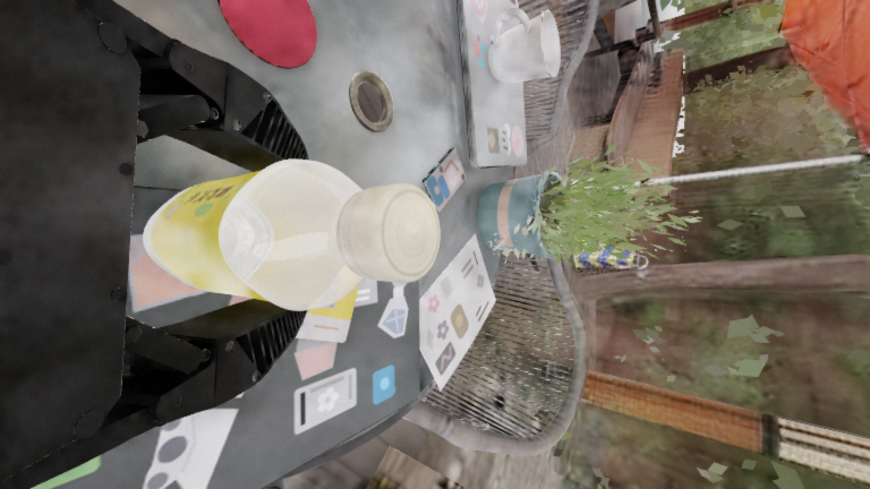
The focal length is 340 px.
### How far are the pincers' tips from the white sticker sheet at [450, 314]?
Looks like 373 mm.

